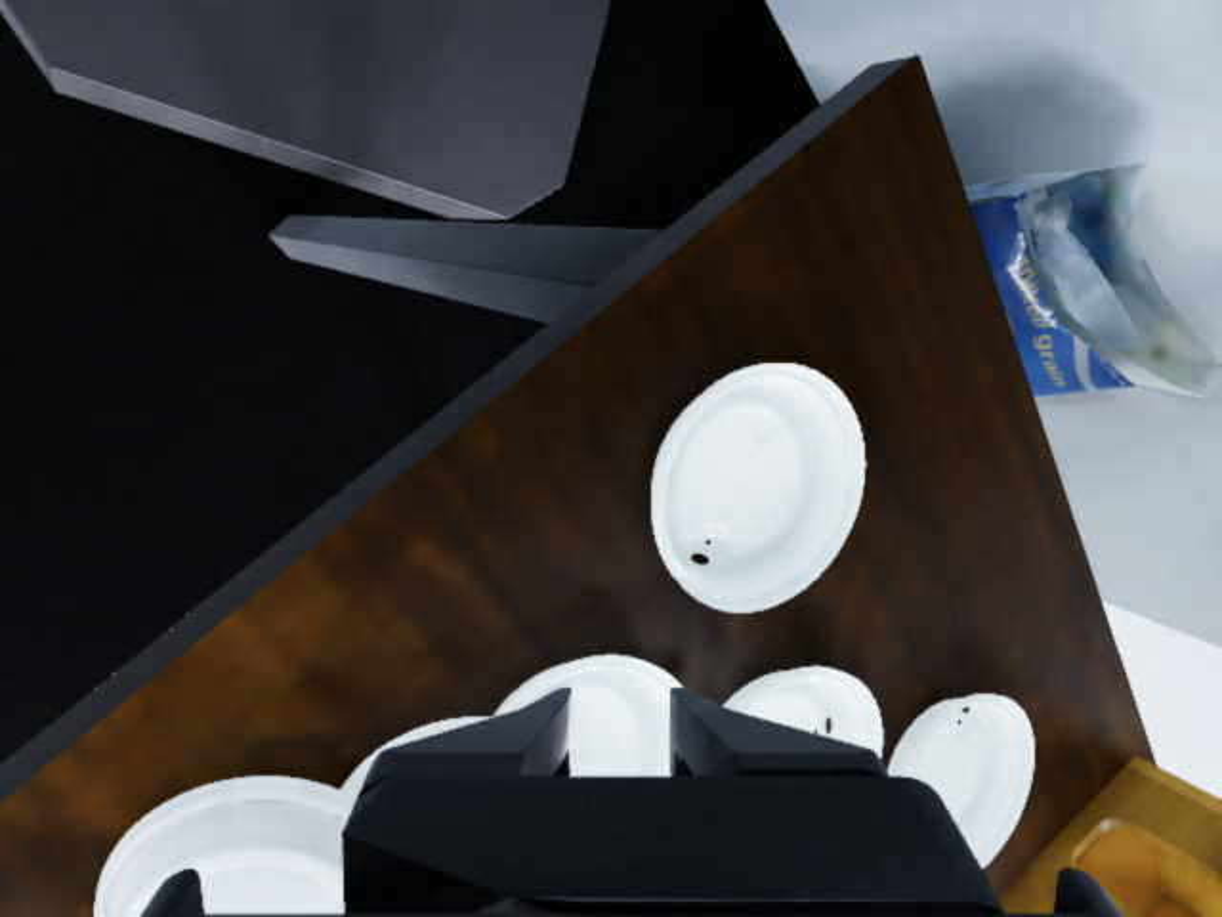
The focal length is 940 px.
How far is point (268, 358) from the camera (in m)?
1.270
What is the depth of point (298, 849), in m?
0.258
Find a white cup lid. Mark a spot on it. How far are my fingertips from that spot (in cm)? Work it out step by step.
Where the fingertips would meet: pixel (621, 718), depth ≈ 19.3 cm
White cup lid: pixel (766, 522), depth ≈ 35.6 cm
Forward = object depth - fingertip depth = 35.6 - 19.3 = 16.3 cm
Right of the fingertips ≈ 5.7 cm
Down from the fingertips ≈ -2.9 cm
Distance = √(forward² + right² + down²) = √(16.3² + 5.7² + (-2.9)²) = 17.5 cm
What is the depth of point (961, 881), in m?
0.095
